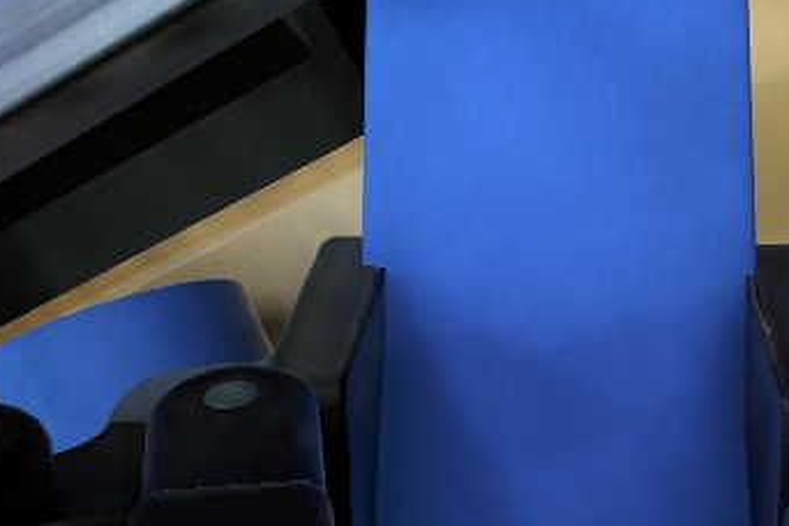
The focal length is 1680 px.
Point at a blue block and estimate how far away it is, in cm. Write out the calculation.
Location: (624, 10)
Edges: (365, 173), (753, 173)
Apparent size = 753 - 365 = 388 px
Actual size: about 3.6 cm
Depth = focal length * actual size / apparent size = 1680 * 3.6 / 388 = 15.6 cm
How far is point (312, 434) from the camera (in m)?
0.12
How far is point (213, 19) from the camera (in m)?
0.37
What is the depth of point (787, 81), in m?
0.26
